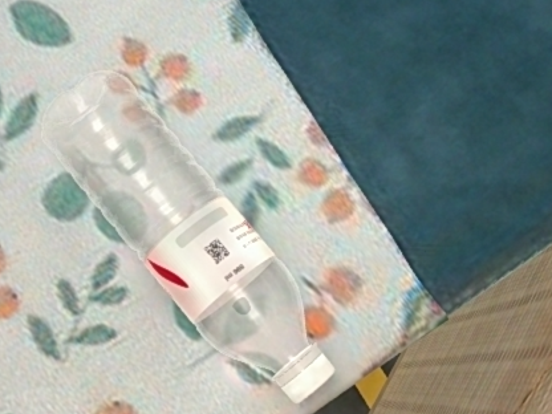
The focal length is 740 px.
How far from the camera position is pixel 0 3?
0.509 m

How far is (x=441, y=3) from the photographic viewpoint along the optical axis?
1.749 feet

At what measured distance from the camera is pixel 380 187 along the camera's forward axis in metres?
0.496

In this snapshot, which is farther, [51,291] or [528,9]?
[528,9]

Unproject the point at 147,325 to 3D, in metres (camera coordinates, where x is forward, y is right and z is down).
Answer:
(0.462, -0.080, 0.075)

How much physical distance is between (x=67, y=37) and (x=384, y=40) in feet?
0.705

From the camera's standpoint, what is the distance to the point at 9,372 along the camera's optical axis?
44.9 centimetres

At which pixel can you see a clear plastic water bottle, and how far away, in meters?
[218, 247], 0.413 meters

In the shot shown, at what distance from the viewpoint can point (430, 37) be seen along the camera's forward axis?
0.526 m

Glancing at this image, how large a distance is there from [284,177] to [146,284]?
113 mm

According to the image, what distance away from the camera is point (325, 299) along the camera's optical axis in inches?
18.66

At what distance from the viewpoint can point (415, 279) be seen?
18.99 inches

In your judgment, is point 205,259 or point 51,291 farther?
point 51,291

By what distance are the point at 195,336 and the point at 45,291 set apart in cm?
9.7

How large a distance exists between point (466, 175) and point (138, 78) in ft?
0.752

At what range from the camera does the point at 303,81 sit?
0.510 metres

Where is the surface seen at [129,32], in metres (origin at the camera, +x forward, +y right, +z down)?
(0.509, -0.098, -0.116)

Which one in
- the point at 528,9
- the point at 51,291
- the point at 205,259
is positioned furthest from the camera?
the point at 528,9
